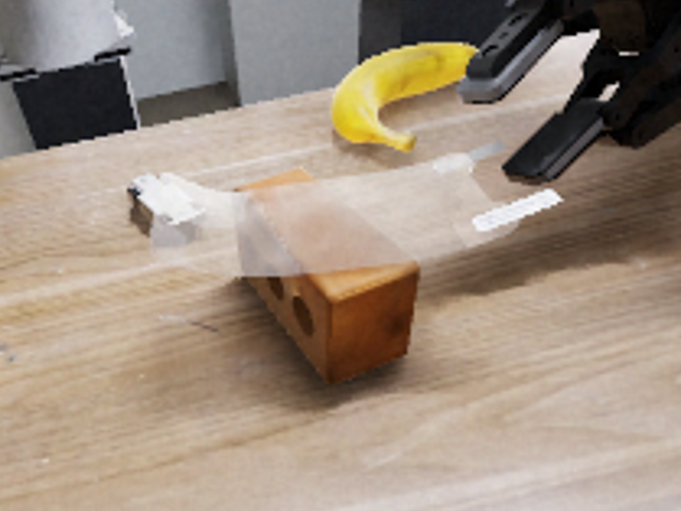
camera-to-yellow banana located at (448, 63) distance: 19 in
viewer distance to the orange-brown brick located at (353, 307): 8 in
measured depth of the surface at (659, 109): 12 in
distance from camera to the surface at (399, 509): 8 in
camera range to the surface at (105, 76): 25 in
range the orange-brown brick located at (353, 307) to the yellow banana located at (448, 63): 13 in
